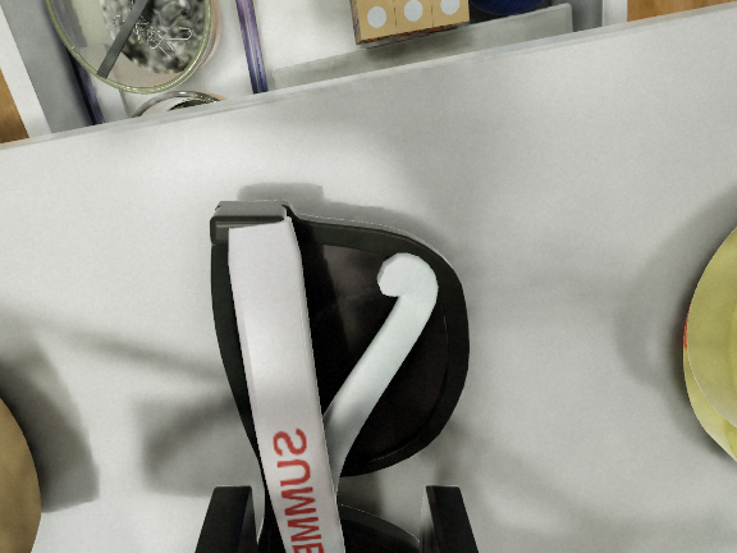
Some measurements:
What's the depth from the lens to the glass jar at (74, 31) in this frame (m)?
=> 0.249
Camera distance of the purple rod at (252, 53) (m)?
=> 0.296
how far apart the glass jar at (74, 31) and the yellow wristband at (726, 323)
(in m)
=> 0.298
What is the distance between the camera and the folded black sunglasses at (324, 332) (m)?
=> 0.097
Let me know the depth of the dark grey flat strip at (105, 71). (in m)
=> 0.249
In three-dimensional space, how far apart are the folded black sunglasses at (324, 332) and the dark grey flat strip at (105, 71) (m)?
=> 0.230
